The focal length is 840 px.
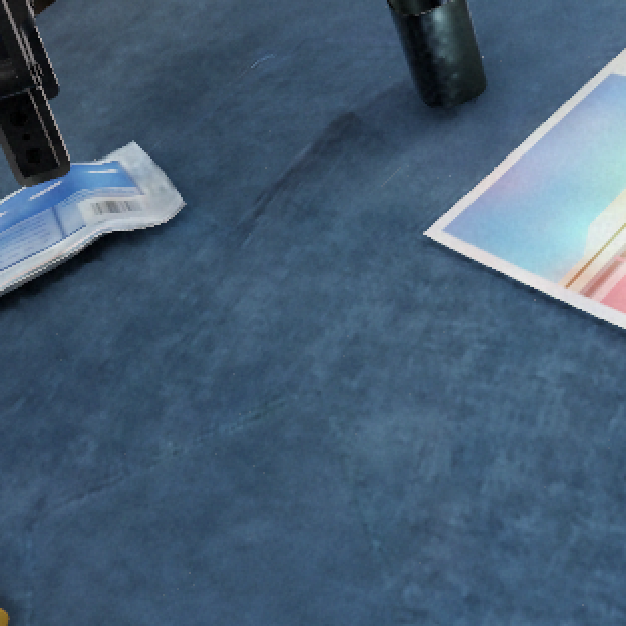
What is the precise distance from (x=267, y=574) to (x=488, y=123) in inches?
8.04

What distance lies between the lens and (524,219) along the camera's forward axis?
302mm

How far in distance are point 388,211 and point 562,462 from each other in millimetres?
131

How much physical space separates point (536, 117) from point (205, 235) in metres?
0.150

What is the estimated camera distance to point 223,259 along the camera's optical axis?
348mm

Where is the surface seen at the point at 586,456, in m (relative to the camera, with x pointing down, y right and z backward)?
(0.038, 0.075, -0.236)

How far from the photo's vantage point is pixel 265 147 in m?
0.395

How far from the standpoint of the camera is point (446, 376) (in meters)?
0.270

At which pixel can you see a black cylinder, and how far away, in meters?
(432, 3), 0.364 meters

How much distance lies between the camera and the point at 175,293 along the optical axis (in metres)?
0.344

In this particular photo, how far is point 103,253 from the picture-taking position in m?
0.380

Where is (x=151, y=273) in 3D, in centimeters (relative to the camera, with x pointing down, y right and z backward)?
(-1.8, -6.9, -35.8)

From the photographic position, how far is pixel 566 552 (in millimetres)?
221

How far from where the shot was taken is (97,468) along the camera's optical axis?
0.295 meters
